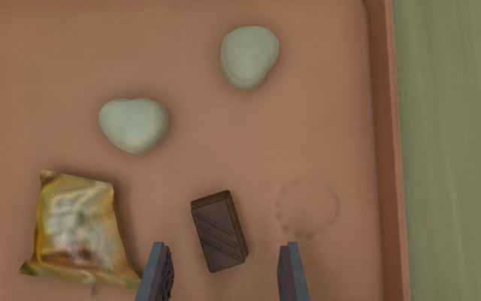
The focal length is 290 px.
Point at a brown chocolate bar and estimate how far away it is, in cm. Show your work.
Pixel: (219, 238)
Edge pixels: (208, 195), (230, 266)
Span in pixels = sqrt((230 - 208)^2 + (266 - 195)^2) = 74 px
Real span ≈ 3.6 cm
Distance = focal length * real span / span in pixels = 290 * 3.6 / 74 = 14.1 cm
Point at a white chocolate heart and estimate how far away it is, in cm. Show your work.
Pixel: (248, 66)
Edge pixels: (249, 26), (249, 90)
Span in pixels = 90 - 26 = 64 px
Real span ≈ 3.1 cm
Distance = focal length * real span / span in pixels = 290 * 3.1 / 64 = 14.0 cm
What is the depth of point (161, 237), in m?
0.153
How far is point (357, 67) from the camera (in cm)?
15.7
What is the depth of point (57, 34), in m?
0.155
